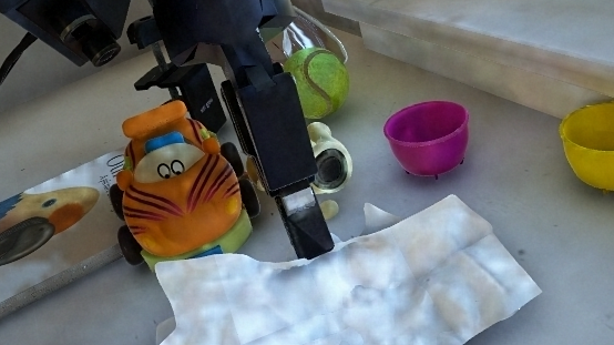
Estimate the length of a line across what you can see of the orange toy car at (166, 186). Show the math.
Actual span ≈ 9.9 cm
Edges: (111, 201), (243, 166)
Span in the image = √((243 - 111)² + (201 - 166)²) = 137 px
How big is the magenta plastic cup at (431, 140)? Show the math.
Actual span ≈ 5.5 cm
Edges: (388, 140), (468, 140)
Span in the image = 468 - 388 = 80 px
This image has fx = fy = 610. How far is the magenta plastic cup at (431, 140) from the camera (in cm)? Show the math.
Distance from the camera = focal length · actual span / span in the image = 610 · 5.5 / 80 = 41.9 cm
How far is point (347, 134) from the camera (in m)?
0.514
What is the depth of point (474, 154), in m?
0.438
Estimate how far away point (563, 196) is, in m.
0.373
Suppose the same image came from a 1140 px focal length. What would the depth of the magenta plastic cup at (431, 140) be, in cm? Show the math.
Distance from the camera = focal length · actual span / span in the image = 1140 · 5.5 / 80 = 78.4 cm
